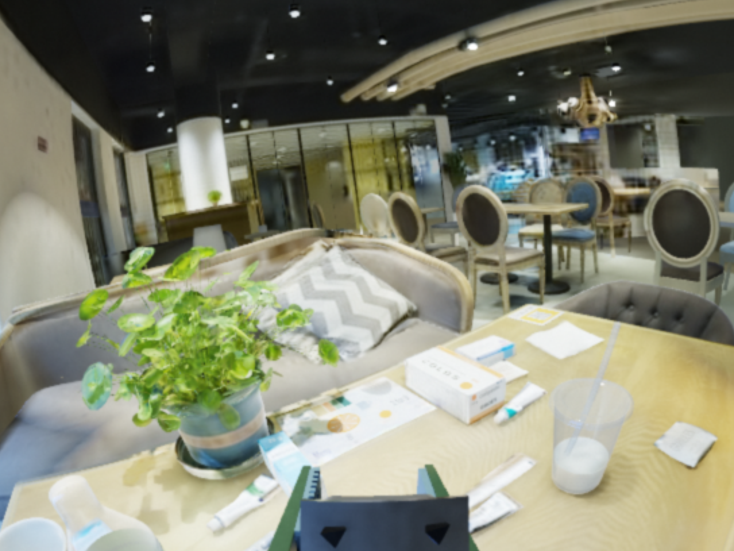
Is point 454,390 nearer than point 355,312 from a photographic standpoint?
Yes

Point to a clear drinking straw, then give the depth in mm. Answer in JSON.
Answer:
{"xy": [615, 332], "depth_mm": 300}

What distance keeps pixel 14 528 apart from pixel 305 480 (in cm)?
28.6

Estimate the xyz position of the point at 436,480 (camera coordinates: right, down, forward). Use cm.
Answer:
(2.7, 7.9, 13.1)

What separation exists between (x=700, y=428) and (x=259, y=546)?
1.827 ft

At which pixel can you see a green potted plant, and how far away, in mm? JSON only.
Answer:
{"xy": [217, 427], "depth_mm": 420}

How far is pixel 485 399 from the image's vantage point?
492 mm

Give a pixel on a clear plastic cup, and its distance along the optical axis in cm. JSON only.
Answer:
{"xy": [579, 463], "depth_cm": 30.5}

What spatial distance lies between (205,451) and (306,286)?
0.97 m

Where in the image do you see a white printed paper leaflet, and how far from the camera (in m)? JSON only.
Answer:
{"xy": [389, 404], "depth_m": 0.569}

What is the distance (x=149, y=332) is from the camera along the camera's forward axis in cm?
34.2

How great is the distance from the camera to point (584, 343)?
648mm

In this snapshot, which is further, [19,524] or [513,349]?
[513,349]

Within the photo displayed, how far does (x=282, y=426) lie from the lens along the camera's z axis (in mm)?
535

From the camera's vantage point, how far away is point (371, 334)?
1312 millimetres

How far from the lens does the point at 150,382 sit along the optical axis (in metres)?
0.35

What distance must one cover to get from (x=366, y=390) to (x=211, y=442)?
280 mm

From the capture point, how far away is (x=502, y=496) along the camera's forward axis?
339 millimetres

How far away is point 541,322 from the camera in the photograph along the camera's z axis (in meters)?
0.79

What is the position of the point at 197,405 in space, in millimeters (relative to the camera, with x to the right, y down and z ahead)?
(-198, 153, 395)

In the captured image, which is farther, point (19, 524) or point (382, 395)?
point (382, 395)
